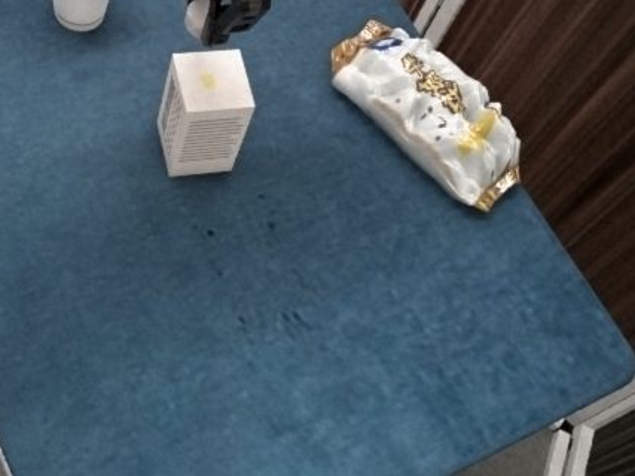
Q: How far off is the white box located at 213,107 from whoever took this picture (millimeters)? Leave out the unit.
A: 808
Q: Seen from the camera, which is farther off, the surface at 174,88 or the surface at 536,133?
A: surface at 536,133
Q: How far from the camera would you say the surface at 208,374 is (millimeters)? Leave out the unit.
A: 812
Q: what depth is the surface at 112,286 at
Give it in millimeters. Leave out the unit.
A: 823
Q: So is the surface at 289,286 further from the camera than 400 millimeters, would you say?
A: Yes.
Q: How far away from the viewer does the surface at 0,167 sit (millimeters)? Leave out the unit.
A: 846
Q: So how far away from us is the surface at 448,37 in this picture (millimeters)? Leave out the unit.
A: 1348
